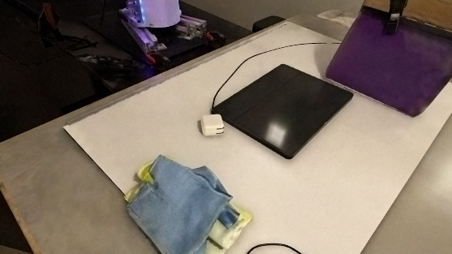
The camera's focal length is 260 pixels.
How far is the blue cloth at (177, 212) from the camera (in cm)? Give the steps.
Physical span ≈ 14.8 cm
Edges: (153, 243), (211, 170)
Span in pixels = √((211 - 153)² + (243 - 170)²) = 93 px
Depth = focal length × physical span / span in pixels = 260 × 14.8 / 93 = 41.4 cm
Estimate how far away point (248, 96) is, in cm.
66.2
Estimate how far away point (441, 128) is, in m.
0.622
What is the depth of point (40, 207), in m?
0.464
